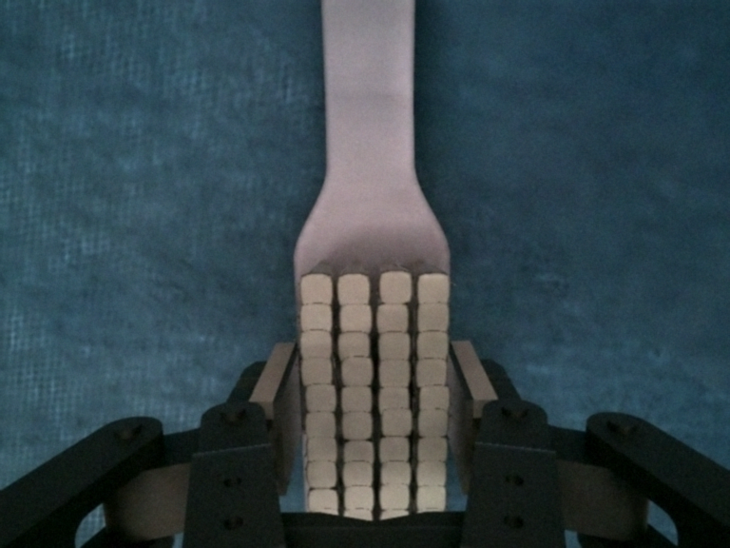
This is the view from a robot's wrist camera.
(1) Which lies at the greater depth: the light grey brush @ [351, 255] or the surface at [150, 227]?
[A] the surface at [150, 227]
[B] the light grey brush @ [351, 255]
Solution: A
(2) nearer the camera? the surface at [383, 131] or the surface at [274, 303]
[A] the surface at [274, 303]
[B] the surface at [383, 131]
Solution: B
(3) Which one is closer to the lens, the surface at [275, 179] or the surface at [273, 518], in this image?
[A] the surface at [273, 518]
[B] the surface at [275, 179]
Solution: A
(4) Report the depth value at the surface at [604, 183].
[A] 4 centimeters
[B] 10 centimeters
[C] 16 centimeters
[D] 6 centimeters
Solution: C
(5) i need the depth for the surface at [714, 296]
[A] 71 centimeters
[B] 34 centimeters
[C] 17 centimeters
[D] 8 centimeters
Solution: C
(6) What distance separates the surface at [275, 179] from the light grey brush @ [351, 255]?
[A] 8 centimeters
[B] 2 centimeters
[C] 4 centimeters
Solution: C
